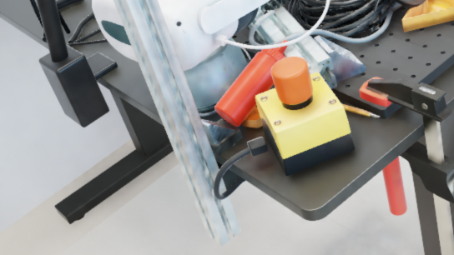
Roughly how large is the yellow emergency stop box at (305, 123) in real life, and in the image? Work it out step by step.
Physical span ≈ 11.3 cm
Opposite edges: (279, 60), (321, 163)
Span in the image = √((321 − 279)² + (163 − 60)²) = 111 px
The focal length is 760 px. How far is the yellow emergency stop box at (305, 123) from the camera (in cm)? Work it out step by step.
Depth = focal length × physical span ÷ span in the image = 760 × 11.3 ÷ 111 = 77.4 cm
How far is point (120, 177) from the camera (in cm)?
190.6
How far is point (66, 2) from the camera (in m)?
1.181
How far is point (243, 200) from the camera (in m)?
1.793
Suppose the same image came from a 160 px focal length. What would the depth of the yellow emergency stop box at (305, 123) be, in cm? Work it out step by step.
Depth = focal length × physical span ÷ span in the image = 160 × 11.3 ÷ 111 = 16.3 cm
